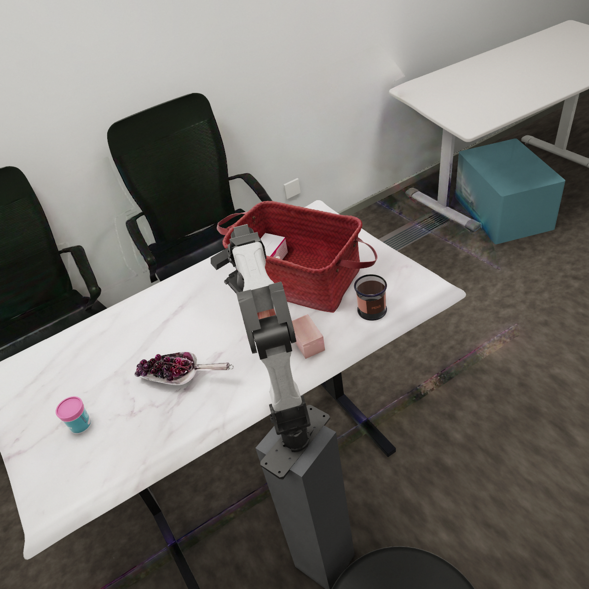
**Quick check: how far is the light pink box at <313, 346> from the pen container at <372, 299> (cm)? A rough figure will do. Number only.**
21

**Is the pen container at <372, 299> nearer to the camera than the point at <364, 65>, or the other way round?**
pen container at <372, 299>

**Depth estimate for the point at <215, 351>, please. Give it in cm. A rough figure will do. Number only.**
159

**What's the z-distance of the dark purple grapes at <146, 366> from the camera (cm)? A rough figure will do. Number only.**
151

